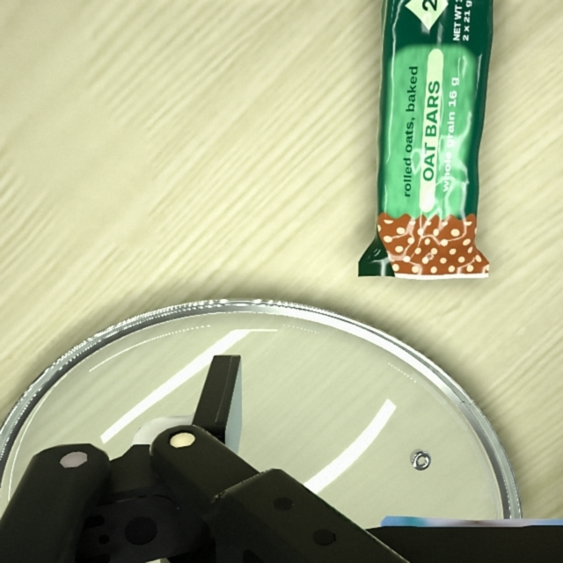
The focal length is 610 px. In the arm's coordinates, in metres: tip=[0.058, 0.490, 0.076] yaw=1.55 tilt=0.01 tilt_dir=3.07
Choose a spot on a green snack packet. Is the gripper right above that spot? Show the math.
Green snack packet: at (418, 57)
Spot straight below the gripper: (364, 273)
Offset right in the image ≈ 0.017 m
Offset up in the image ≈ 0.085 m
Image right, in the arm's axes = (cos(yaw), sin(yaw)) = (cos(1.55), sin(1.55)) = (0.021, 1.000)
Image up, in the arm's axes = (-sin(yaw), cos(yaw)) = (-1.000, 0.021)
Move = offset right * image right + offset up * image up = 0.017 * (0.021, 1.000) + 0.085 * (-1.000, 0.021) = (-0.085, 0.019) m
Goal = tip + move = (0.058, 0.490) + (-0.085, 0.019) = (-0.027, 0.509) m
Distance to move = sqrt((-0.085)^2 + 0.019^2) = 0.087 m
Lined up (within 0.02 m)? 0.087 >= 0.02, so no
